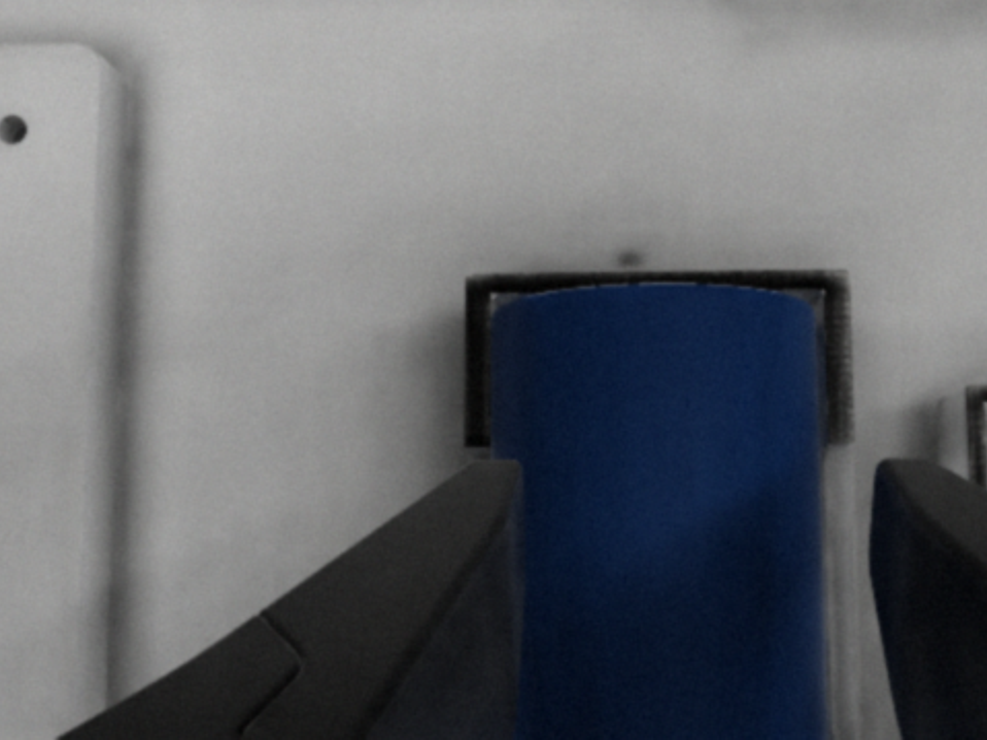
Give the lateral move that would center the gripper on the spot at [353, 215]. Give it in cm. That's 3.8 cm to the left.
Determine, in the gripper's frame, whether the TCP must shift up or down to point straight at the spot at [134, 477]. Shift down.
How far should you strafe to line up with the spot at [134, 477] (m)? 0.063 m to the left, more or less.
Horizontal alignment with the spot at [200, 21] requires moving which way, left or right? Looks like left.
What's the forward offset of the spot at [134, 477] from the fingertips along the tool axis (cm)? Looks like 4.0 cm.
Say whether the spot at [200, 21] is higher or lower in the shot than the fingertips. In the shot, the spot at [200, 21] appears higher than the fingertips.
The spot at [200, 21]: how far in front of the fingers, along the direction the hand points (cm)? 6.8 cm or so.
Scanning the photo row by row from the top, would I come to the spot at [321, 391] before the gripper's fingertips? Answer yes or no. Yes.
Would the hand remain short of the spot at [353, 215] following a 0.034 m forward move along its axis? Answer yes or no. Yes.
